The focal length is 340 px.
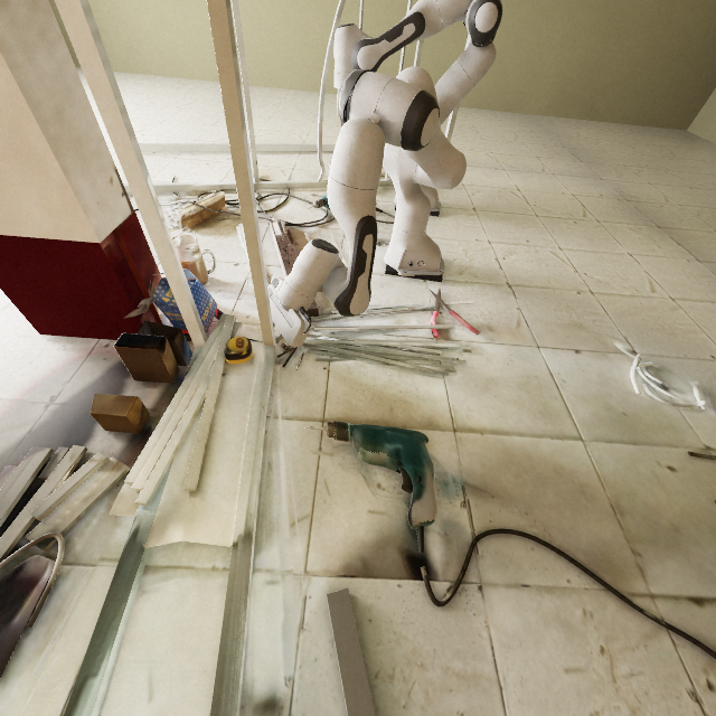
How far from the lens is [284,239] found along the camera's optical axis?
125.0cm

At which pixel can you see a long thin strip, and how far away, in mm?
(159, 473), 631 mm

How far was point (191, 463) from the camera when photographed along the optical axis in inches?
25.38

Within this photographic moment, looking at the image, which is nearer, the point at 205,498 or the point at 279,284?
the point at 205,498

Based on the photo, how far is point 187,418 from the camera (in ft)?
2.333

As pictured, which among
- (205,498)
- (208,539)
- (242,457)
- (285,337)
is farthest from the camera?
(285,337)

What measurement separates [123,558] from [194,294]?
0.586 meters

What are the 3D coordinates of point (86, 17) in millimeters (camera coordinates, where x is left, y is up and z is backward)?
(342, 430, -426)

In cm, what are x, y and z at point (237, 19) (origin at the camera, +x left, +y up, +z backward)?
(41.3, 116.2, -115.9)

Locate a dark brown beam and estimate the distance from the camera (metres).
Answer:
(289,260), 1.164 metres

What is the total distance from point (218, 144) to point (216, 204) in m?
0.732

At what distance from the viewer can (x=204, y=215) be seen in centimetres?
135.3

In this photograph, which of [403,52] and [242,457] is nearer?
[242,457]

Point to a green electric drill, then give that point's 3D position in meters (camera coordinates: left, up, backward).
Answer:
(415, 473), at (-0.114, -0.229, -0.667)

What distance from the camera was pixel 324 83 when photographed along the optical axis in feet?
4.386

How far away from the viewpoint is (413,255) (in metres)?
1.159

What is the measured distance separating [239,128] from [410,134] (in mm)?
327

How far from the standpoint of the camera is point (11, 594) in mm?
523

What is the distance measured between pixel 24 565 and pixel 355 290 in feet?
2.576

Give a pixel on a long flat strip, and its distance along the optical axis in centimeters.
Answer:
[213,501], 61.6 centimeters

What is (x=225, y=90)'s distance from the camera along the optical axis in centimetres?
50.9
